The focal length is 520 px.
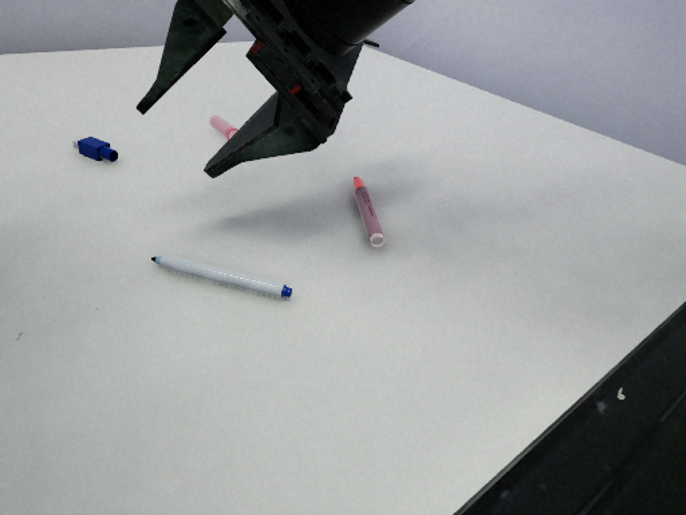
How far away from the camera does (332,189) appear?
17.20 inches

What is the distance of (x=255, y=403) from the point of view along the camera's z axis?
0.245 metres

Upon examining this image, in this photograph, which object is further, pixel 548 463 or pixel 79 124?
pixel 79 124

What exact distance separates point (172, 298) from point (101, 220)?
0.331ft

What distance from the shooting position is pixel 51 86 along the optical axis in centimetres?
55.8

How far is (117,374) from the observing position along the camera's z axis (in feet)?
0.816

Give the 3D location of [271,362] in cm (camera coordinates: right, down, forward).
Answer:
(-3.7, 5.4, 26.7)

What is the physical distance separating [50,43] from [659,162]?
0.758 m

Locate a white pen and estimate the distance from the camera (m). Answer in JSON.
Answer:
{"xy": [267, 284], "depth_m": 0.306}

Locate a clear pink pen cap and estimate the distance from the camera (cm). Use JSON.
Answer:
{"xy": [224, 126], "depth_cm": 49.2}

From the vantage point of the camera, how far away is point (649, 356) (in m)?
0.324

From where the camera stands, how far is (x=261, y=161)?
46.6 cm

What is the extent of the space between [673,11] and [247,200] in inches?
21.88

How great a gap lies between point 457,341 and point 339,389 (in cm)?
8.0

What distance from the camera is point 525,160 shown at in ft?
1.795

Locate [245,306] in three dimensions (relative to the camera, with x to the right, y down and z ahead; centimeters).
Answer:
(-5.6, 2.8, 30.1)

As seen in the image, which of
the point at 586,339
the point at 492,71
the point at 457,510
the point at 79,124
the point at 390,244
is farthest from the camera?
the point at 492,71

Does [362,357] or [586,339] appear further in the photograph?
[586,339]

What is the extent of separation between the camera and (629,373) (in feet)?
1.013
